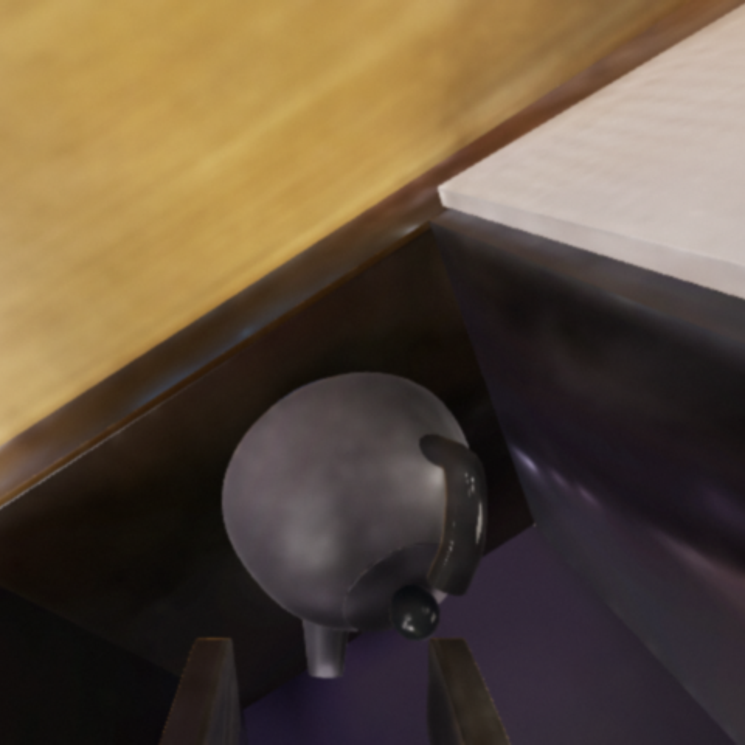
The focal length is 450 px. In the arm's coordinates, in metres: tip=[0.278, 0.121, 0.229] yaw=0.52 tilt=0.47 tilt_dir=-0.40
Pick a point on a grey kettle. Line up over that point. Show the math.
Grey kettle: at (387, 471)
Going straight down, the gripper lands at: (232, 360)
Error right in the picture ≈ 0.048 m
Error up in the picture ≈ -0.019 m
Picture right, in the arm's axes = (cos(yaw), sin(yaw)) = (cos(0.52), sin(0.52)) = (0.868, 0.497)
Picture up, in the arm's axes = (-sin(yaw), cos(yaw)) = (-0.497, 0.868)
Move = error right * picture right + error up * picture up = 0.048 * (0.868, 0.497) + (-0.019) * (-0.497, 0.868) = (0.051, 0.007) m
New position = tip + move = (0.278, 0.121) + (0.051, 0.007) = (0.329, 0.128) m
Distance to move = sqrt(0.051^2 + 0.007^2) = 0.051 m
Lined up already (within 0.02 m)? 0.051 >= 0.02, so no
